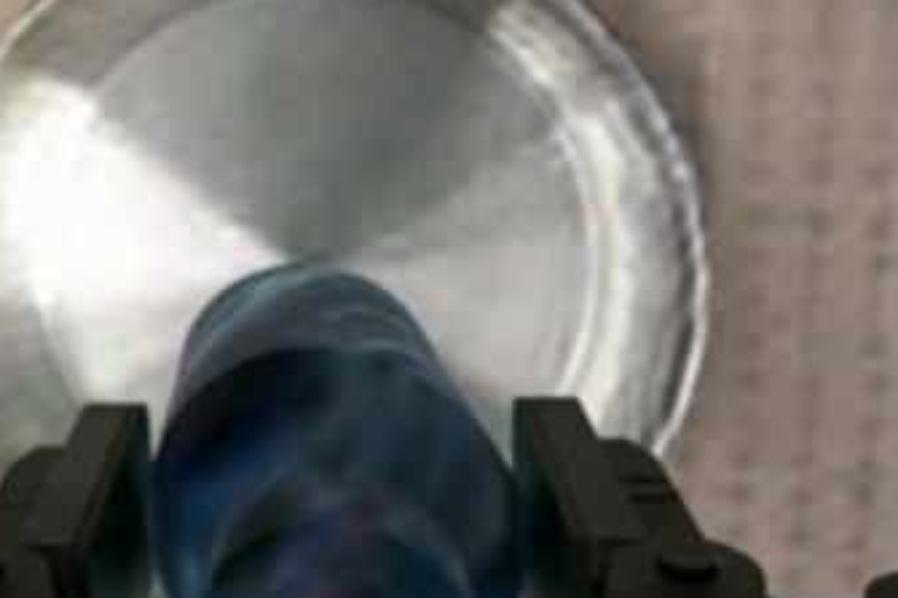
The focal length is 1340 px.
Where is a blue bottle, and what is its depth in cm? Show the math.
Pixel: (253, 457)
Opposite edges: (150, 472), (524, 515)
Size in the image = √((524 - 150)² + (515 - 472)²) = 376 px
Physical size ≈ 3.9 cm
Distance from the camera = focal length · physical size / size in the image = 1340 · 3.9 / 376 = 13.9 cm
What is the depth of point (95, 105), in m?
0.255
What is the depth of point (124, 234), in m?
0.259
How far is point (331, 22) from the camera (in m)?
0.249
